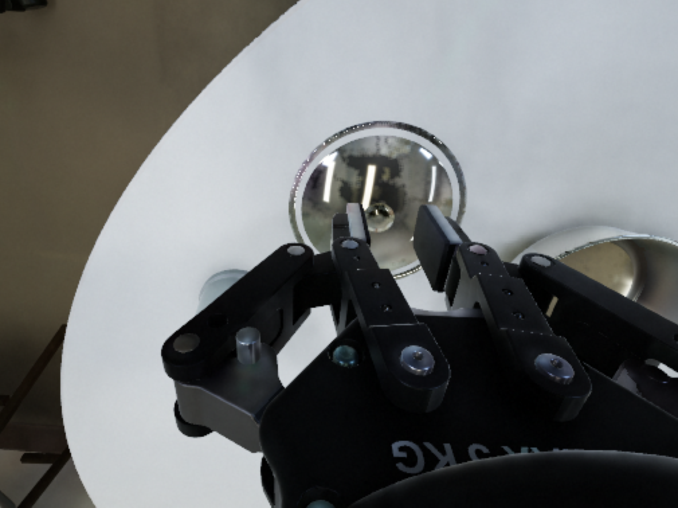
Compared with the fingertips, the surface at x=403, y=204 sits off to the side by 10 millimeters to the right.
The surface at x=98, y=300 lies at roughly 228 millimeters from the camera.
Measured left/right from the fingertips, the surface at x=569, y=168 sits 90 millimeters to the right.
For the fingers to line up with the surface at x=98, y=300, the hand should shift 166 millimeters to the left.
The remaining forward travel before the fingers are even with the surface at x=403, y=204 is 17 millimeters.
The distance from the camera to the surface at x=569, y=168 is 180 millimeters.
